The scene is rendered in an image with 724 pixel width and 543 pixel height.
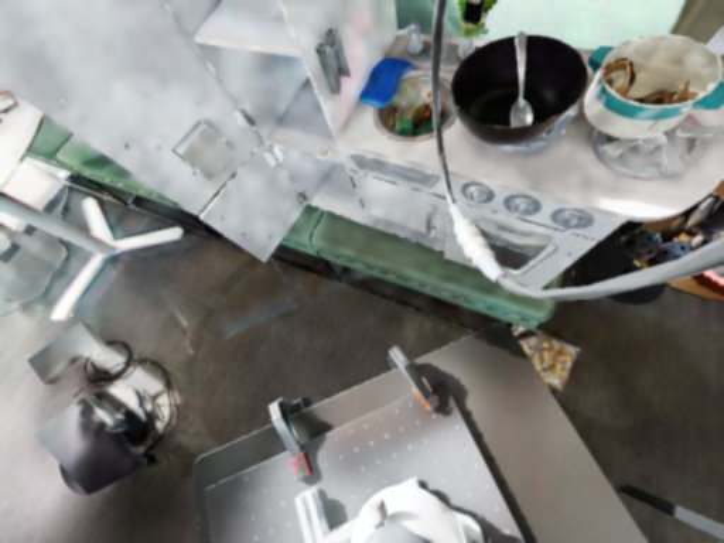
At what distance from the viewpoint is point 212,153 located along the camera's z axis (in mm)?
622

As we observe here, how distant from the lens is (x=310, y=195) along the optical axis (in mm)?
979

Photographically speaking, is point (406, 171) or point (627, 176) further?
point (406, 171)

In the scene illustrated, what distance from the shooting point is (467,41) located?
0.504 metres

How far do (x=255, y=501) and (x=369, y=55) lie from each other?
0.800 meters

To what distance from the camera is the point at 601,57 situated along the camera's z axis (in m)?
0.390

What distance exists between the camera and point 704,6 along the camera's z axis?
685mm

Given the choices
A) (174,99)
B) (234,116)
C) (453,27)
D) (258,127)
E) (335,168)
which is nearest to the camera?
(174,99)

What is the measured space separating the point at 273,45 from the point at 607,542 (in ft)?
2.700

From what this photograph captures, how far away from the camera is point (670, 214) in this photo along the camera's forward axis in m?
0.383

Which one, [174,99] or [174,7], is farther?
[174,99]

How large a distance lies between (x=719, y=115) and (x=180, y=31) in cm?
85.1

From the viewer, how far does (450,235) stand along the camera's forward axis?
69.1cm

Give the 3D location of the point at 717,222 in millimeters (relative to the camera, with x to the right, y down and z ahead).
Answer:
(997, -137, 806)

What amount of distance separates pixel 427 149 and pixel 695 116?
380 mm

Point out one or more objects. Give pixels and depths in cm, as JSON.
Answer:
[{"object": "sink basin", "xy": [416, 95], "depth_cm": 58.9}, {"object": "cream round container", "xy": [666, 65], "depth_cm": 39.7}, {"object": "black wok pan", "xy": [495, 79], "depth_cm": 46.8}, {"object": "spoon", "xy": [521, 112], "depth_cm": 43.9}]

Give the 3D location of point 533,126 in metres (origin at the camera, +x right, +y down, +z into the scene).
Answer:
(0.221, -0.187, 0.371)

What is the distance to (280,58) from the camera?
678 mm
